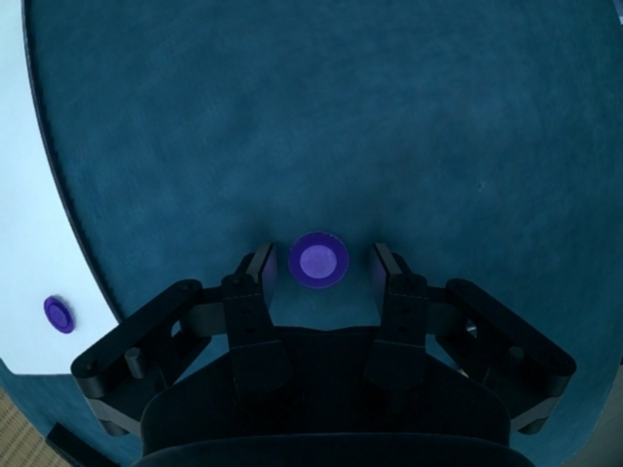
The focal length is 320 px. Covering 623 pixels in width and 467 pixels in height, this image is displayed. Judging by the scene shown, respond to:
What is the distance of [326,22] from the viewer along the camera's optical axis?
0.125 meters

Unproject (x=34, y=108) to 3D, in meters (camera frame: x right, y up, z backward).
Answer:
(-0.167, 0.075, -0.129)

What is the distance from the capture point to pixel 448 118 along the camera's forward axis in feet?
0.451

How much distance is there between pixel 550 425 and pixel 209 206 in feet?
1.226

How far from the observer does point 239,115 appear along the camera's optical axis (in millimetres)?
139

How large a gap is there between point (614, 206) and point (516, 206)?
0.096 metres

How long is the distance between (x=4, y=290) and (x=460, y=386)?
12.19 inches

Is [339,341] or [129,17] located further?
[129,17]

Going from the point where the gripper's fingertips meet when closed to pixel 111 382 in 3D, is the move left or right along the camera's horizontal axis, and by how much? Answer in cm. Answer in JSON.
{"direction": "left", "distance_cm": 5.7}

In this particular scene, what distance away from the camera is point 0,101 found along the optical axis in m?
0.126

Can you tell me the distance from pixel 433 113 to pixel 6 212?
0.913ft

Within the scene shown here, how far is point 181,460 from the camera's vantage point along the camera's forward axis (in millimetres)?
25

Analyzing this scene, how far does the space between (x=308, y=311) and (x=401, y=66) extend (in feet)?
0.446

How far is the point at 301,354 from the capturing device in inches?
2.98

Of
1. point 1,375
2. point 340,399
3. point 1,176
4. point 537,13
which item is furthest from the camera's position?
point 1,375

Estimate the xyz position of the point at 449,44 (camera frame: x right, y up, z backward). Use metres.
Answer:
(0.067, 0.092, -0.125)

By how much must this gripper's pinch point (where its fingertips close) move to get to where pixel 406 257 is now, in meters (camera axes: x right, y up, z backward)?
(0.044, 0.003, -0.007)

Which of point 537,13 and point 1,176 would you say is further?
point 1,176

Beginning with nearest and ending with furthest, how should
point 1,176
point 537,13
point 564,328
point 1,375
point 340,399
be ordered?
point 340,399 < point 537,13 < point 1,176 < point 564,328 < point 1,375

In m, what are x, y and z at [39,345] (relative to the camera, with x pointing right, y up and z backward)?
(-0.232, -0.096, -0.188)

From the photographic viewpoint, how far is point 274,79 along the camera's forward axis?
134 mm

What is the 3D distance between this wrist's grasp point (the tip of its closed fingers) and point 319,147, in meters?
0.056

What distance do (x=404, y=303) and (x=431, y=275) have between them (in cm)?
8.6

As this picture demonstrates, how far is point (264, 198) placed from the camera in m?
0.152

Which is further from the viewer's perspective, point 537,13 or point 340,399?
point 537,13

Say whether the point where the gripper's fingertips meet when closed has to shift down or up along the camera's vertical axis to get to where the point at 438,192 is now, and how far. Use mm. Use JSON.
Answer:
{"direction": "up", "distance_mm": 36}

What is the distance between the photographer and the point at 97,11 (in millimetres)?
118
